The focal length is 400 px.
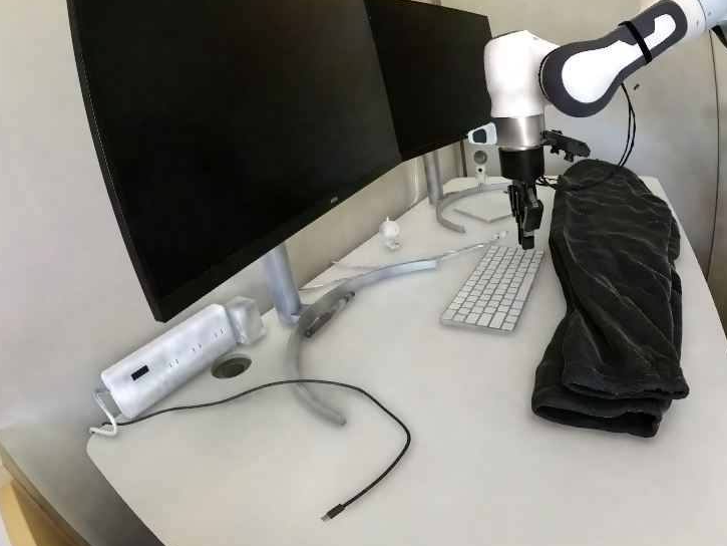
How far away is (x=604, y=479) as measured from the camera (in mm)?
286

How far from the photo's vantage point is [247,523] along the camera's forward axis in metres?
0.317

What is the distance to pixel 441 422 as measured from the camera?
1.338 feet

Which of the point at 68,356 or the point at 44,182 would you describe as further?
the point at 68,356

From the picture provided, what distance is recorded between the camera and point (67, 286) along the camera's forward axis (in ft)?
1.397

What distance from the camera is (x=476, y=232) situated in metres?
0.889

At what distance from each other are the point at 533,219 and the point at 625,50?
29.3 centimetres

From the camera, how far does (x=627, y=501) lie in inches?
10.09

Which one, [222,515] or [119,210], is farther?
[222,515]

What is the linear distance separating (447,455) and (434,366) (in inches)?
5.74

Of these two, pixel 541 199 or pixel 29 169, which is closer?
pixel 29 169

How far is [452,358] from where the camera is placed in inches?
19.84

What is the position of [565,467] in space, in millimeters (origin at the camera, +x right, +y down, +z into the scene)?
(188, 186, 313)

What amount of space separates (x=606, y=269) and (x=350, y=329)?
1.349 ft

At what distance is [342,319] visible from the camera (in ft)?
2.120

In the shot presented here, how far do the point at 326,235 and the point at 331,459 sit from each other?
572 millimetres

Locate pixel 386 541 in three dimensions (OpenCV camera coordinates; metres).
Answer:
(0.022, 0.229, 0.287)
